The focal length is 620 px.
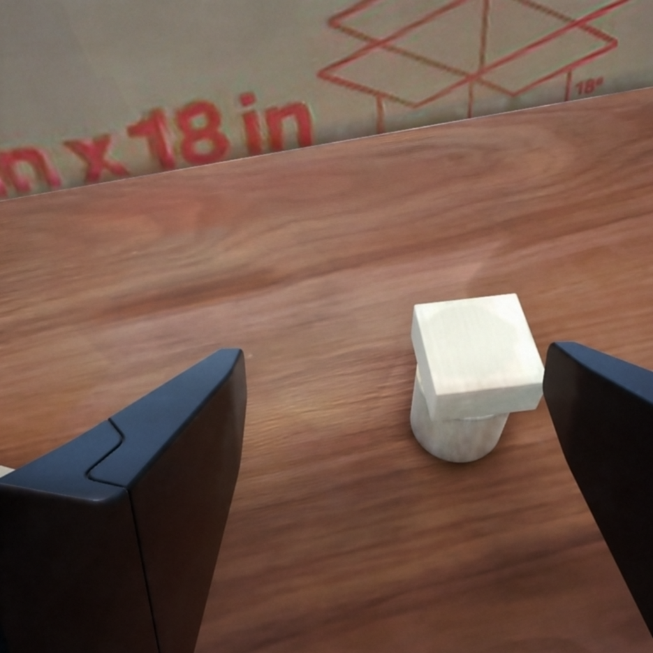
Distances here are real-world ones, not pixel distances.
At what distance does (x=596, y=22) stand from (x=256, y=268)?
21.1 cm

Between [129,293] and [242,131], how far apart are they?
107 mm

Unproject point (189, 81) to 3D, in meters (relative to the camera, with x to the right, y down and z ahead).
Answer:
(-0.062, -0.111, 0.280)

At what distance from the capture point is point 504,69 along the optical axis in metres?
0.307

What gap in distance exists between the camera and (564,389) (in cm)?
10.3

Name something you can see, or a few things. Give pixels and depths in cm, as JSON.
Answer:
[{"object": "wooden block", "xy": [497, 363], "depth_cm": 15.9}]

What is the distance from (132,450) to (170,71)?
0.813 feet

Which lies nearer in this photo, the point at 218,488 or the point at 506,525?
the point at 218,488

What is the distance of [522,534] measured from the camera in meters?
0.178

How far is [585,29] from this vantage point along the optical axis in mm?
302

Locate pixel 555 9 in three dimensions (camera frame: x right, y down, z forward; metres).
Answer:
(0.109, -0.151, 0.294)

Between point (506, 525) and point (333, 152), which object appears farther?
point (333, 152)

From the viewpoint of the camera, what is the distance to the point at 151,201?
0.883 feet

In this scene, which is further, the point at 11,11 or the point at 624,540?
the point at 11,11

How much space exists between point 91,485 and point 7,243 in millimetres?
231

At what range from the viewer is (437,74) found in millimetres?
302

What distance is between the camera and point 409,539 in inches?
7.02

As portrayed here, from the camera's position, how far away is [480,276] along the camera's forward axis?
23.6 cm
